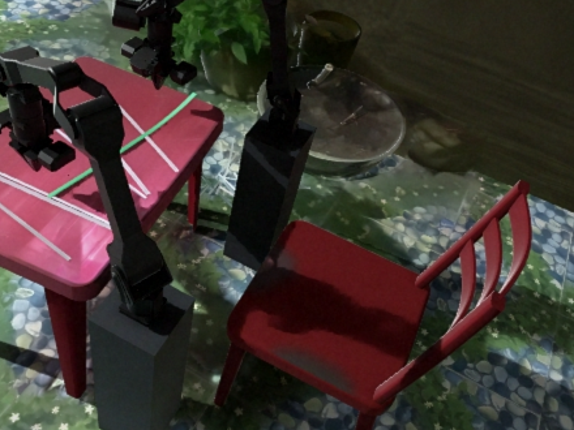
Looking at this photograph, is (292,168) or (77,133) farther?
(292,168)

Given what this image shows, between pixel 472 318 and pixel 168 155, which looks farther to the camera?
pixel 168 155

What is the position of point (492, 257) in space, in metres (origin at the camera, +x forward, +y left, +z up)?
(1.145, -0.397, -0.081)

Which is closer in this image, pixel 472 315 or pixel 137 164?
pixel 472 315

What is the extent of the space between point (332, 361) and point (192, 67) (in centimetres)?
73.5

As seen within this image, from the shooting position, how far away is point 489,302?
0.923 m

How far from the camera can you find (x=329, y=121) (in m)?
2.120

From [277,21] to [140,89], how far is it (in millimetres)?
443

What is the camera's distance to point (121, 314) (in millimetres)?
1055

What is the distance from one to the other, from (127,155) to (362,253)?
615mm

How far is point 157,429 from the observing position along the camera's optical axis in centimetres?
132.7

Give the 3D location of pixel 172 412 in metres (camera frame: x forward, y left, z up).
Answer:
(1.415, 0.276, -0.477)

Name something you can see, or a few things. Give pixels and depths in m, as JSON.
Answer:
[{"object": "red chair", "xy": [351, 347], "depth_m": 1.276}]

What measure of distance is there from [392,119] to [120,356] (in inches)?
58.05

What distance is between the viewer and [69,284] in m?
1.075

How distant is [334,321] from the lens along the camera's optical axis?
1.312 metres

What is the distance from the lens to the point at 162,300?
3.442 ft

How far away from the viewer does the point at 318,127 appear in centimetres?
209.6
